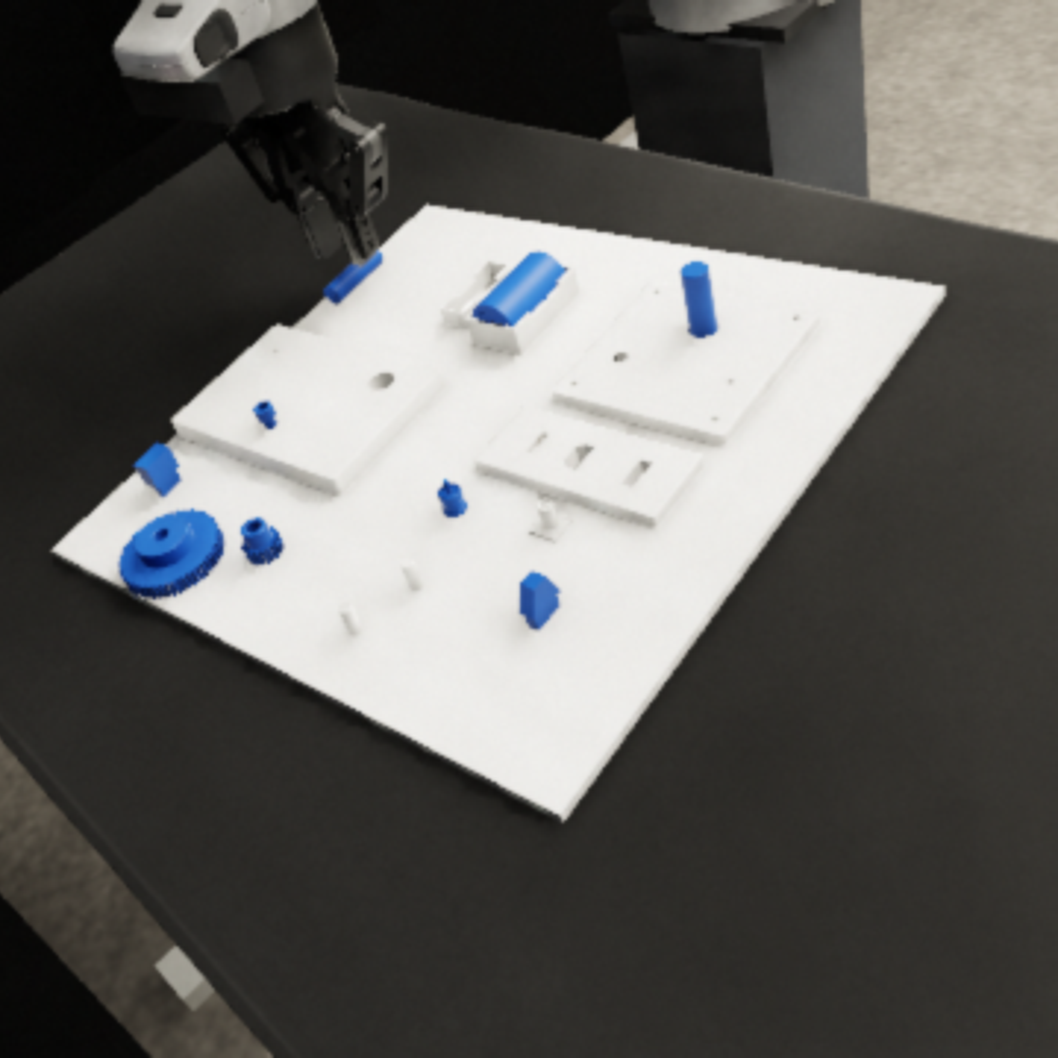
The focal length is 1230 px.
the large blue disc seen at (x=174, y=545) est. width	0.061 meters
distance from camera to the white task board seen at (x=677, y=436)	0.661 meters
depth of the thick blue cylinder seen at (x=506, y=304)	0.743 meters
